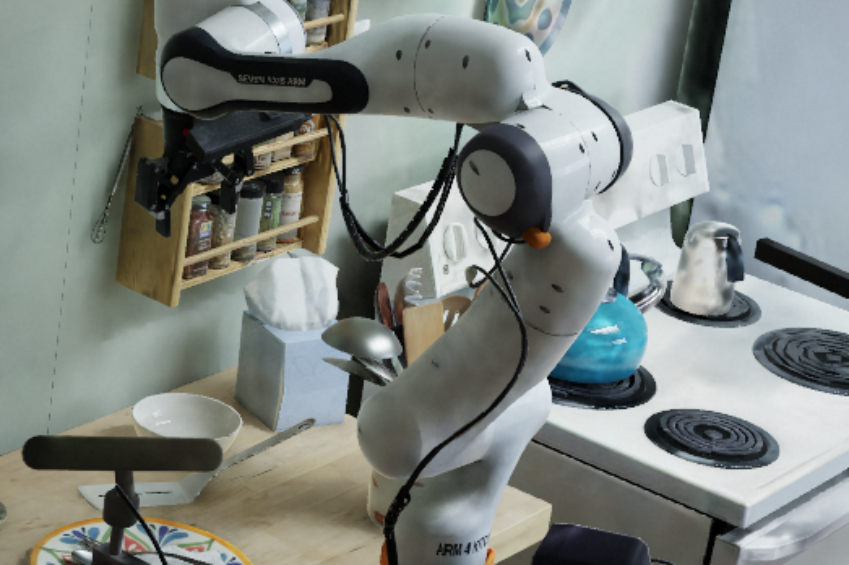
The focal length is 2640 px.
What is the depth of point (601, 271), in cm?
267.0
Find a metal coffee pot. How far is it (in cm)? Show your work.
Location: (715, 255)
Edges: (699, 314), (724, 222)
Apparent size = sqrt((724 - 699)^2 + (314 - 222)^2) = 95 px
True size: about 14.8 cm
Depth = focal length * true size / apparent size = 2640 * 14.8 / 95 = 411.3 cm
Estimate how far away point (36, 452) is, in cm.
230.7
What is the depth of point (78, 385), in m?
3.451
